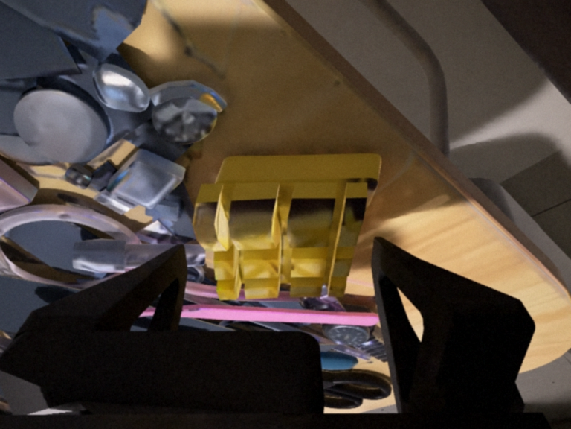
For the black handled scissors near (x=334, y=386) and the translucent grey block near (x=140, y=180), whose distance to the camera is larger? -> The black handled scissors.
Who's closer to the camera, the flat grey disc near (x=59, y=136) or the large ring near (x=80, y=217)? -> The flat grey disc.
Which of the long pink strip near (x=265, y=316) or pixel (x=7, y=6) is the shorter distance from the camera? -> Pixel (x=7, y=6).
